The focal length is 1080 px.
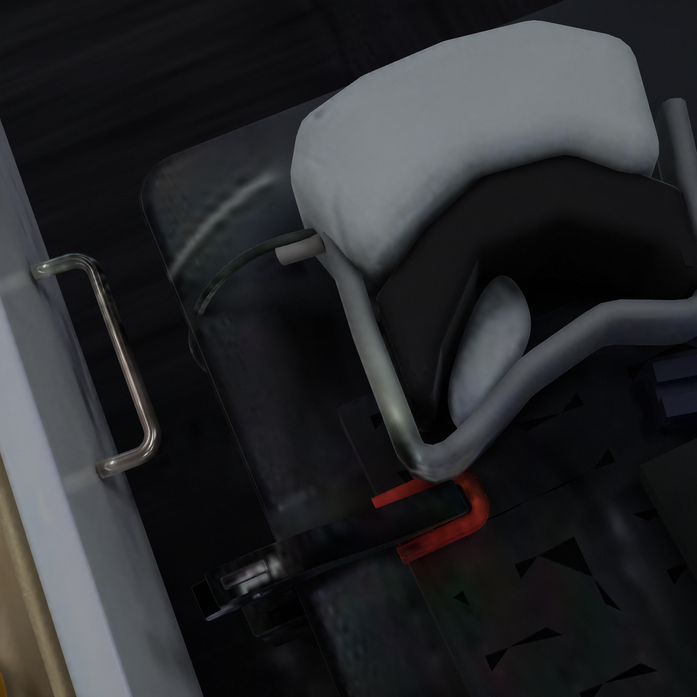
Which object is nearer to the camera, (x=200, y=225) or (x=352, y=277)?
(x=352, y=277)

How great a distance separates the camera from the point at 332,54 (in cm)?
141.5

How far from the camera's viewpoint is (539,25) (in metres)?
0.418

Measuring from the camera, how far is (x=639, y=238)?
401mm

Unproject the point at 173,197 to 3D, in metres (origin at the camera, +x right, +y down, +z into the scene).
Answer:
(-0.081, -0.069, 0.498)

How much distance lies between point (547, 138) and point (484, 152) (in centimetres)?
2.4

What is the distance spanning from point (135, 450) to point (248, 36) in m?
1.076

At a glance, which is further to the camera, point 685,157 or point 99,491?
point 99,491

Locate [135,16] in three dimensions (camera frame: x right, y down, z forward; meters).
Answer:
(-0.286, -0.447, 1.458)

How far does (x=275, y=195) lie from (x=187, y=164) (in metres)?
0.045

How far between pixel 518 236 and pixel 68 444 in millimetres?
193

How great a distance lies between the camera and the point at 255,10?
144.7 cm

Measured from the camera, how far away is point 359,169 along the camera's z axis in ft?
1.314

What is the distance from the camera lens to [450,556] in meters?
0.417

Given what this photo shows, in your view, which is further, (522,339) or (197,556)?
(197,556)

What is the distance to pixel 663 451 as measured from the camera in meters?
0.423

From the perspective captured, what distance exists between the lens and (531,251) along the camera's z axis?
422 millimetres

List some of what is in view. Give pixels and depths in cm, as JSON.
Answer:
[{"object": "headset", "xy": [452, 233], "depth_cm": 40.3}]
